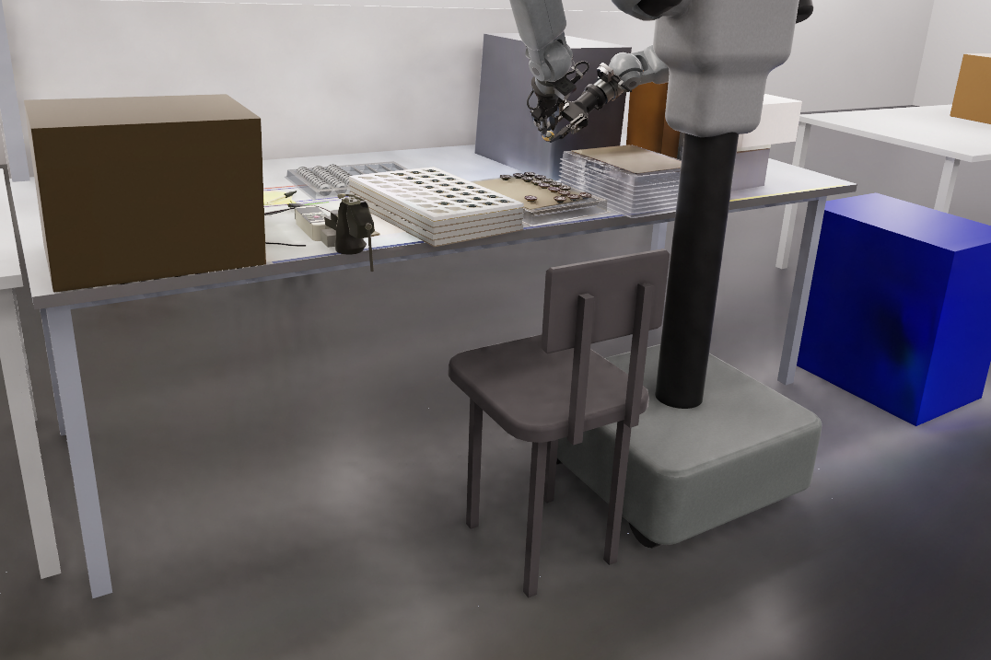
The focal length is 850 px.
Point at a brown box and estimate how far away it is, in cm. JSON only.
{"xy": [129, 202], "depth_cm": 154.3}
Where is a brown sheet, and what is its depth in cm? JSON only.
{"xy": [621, 156], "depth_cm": 236.8}
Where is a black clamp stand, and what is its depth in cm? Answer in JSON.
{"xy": [346, 223], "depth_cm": 179.1}
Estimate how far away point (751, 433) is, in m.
2.154
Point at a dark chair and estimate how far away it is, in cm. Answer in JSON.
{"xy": [545, 402], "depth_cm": 183.1}
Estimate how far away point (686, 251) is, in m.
2.111
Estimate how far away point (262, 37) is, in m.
2.423
